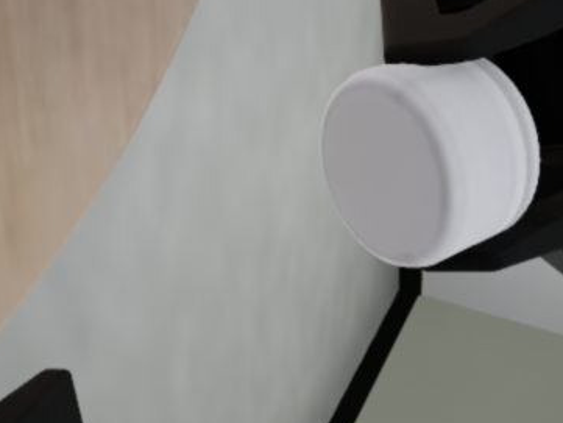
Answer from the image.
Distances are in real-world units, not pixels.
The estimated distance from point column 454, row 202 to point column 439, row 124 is 1.2 cm.
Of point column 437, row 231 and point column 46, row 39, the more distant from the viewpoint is point column 46, row 39.
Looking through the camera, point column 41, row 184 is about 41.8 cm away.
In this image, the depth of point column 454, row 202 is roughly 13.4 cm.
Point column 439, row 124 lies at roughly 13.2 cm from the camera.
